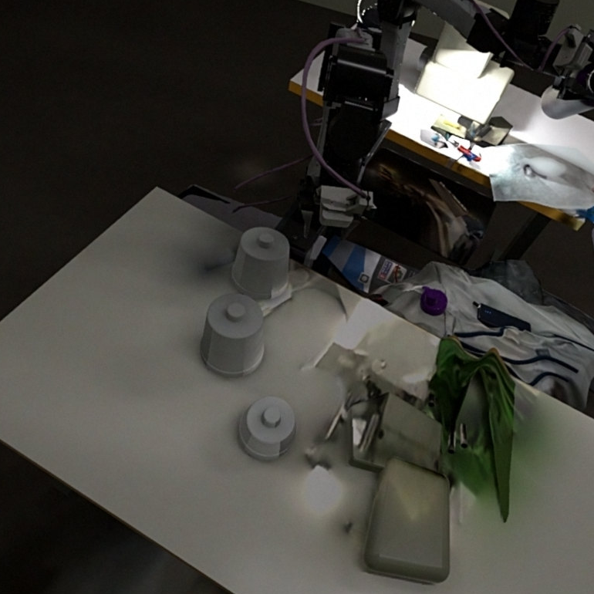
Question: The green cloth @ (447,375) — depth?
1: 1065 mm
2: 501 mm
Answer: 1

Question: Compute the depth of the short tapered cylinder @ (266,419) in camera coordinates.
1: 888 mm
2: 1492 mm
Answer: 1

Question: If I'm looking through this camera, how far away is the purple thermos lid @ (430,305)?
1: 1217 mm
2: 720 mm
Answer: 1

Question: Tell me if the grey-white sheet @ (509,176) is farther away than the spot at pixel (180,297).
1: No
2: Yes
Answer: 2

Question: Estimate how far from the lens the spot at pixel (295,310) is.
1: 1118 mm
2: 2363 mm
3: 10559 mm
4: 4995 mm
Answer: 1

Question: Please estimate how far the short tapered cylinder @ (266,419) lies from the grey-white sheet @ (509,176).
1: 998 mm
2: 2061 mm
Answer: 1

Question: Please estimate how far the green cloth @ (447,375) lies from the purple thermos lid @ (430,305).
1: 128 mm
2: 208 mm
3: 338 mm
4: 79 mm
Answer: 2

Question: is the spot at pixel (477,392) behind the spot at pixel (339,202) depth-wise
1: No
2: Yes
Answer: 2

